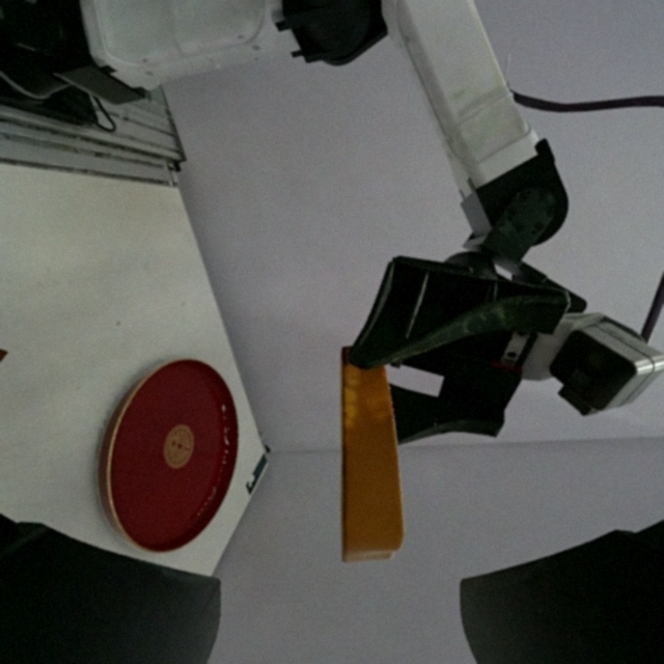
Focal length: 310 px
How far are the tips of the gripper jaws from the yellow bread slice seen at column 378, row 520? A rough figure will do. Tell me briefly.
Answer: 4 cm, roughly.
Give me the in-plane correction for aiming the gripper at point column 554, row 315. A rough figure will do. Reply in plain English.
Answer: Needs 12 cm to the right and 7 cm up to point at point column 554, row 315.
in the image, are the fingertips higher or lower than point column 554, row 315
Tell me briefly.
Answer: The fingertips are lower in the image.
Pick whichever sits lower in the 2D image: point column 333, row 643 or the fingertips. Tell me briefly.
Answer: In the 2D image, point column 333, row 643 appears lower than the fingertips.
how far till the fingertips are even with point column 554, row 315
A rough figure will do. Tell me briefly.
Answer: Looks like 9 cm.
